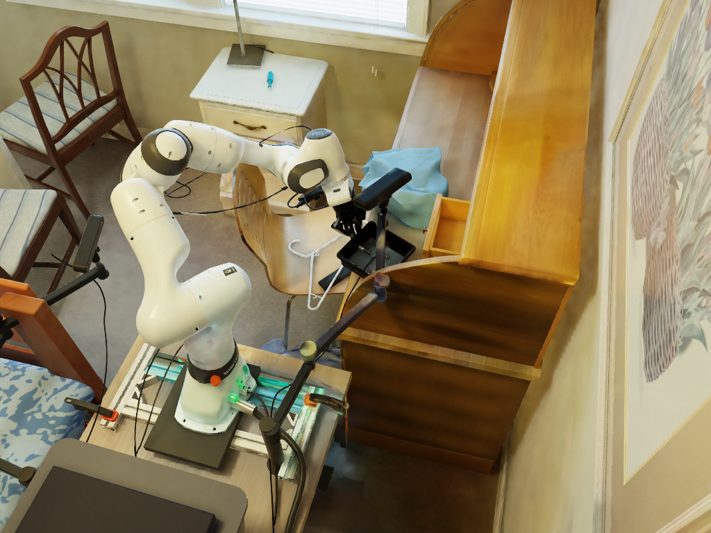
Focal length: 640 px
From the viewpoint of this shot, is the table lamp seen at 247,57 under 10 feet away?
Yes.
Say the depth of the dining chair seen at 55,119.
About 9.2 feet.
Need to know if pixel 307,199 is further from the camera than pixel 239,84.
No.
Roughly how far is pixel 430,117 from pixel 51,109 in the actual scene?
About 5.7 feet.
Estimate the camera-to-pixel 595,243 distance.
About 4.9 feet.
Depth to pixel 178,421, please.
About 5.1 feet.
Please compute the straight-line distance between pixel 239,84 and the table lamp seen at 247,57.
About 0.5 feet.
